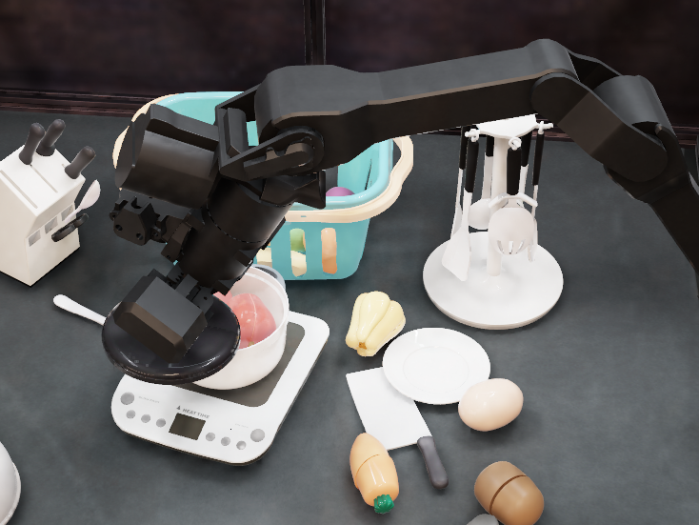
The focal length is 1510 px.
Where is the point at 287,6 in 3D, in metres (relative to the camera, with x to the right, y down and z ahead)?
(-0.067, -0.275, 1.625)

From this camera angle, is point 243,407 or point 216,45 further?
point 216,45

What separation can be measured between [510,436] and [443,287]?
7.67 inches

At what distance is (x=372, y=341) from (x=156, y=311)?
313 millimetres

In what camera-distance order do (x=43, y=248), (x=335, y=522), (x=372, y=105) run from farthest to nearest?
(x=43, y=248), (x=335, y=522), (x=372, y=105)

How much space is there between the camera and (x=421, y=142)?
167.5 centimetres

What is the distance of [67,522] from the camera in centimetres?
127.7

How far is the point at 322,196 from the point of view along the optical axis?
3.673ft

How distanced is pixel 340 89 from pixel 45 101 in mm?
722

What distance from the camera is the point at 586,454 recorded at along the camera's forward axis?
1331 mm

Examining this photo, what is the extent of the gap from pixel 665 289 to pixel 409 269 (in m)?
0.25

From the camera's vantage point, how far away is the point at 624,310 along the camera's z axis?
4.821 feet

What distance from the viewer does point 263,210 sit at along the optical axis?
1.11 meters

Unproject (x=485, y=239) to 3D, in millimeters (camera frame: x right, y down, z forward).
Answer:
(138, -23, 1534)

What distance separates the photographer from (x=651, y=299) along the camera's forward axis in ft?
4.86

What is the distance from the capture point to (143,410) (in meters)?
1.33

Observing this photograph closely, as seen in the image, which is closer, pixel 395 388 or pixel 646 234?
pixel 395 388
